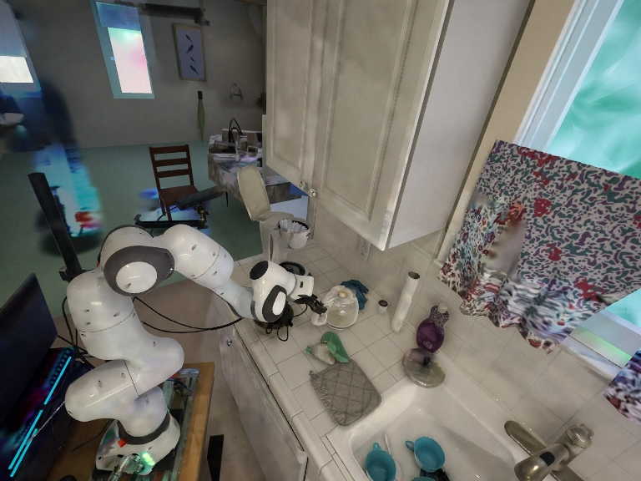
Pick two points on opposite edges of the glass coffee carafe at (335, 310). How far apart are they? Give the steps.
Physical size ≈ 17.2 cm
Edges: (332, 328), (340, 285)
Size in pixels = √((340 - 332)² + (328 - 285)²) = 44 px
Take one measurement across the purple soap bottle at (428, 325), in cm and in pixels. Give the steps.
Physical size ≈ 9.1 cm
Edges: (419, 323), (444, 329)
Size in pixels = √((444 - 419)² + (329 - 323)²) = 26 px
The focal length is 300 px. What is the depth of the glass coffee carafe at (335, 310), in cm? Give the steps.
Depth = focal length · physical size / size in pixels = 300 · 17.2 / 44 = 117.3 cm
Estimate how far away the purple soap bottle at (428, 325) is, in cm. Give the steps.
Depth = focal length · physical size / size in pixels = 300 · 9.1 / 26 = 105.0 cm
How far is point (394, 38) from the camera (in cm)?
67.0
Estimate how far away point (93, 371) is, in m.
0.704
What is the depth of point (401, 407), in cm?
110.5
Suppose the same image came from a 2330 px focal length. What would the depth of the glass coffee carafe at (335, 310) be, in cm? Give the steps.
Depth = focal length · physical size / size in pixels = 2330 · 17.2 / 44 = 910.8 cm
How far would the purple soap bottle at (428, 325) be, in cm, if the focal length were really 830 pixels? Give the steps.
Depth = focal length · physical size / size in pixels = 830 · 9.1 / 26 = 290.5 cm
